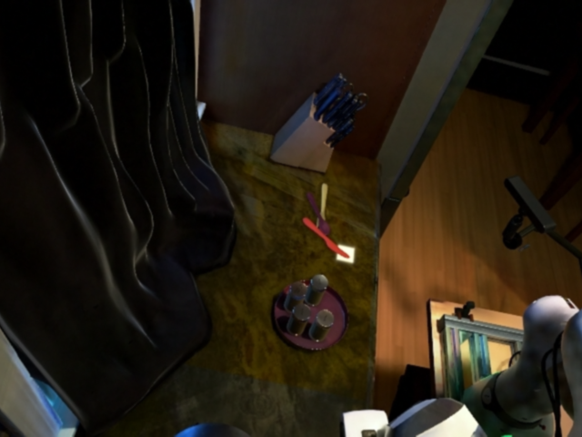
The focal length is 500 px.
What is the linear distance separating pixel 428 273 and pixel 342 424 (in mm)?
1984

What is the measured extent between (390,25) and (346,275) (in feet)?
2.192

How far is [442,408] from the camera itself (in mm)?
596

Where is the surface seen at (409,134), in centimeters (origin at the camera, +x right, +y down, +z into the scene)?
(38.1, -27.0, 158.7)

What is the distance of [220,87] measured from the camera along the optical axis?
4.987 ft

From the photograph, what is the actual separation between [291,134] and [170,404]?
0.802 metres

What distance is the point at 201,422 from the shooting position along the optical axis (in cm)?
107.1

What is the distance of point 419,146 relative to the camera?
1619 millimetres

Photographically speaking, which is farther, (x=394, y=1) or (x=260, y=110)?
(x=260, y=110)

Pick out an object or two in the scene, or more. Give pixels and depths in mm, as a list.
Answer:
- wooden knife block [308, 133]: 1449 mm

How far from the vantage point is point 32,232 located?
2.206ft

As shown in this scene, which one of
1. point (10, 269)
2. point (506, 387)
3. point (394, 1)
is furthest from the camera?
point (394, 1)

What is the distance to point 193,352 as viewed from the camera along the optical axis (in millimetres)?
1153

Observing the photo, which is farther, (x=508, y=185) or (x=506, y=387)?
(x=508, y=185)

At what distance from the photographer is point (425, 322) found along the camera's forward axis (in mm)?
2375

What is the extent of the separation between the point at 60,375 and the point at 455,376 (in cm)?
90.1

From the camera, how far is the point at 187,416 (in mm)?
1074

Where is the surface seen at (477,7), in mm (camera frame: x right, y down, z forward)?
(470, -529, 1242)
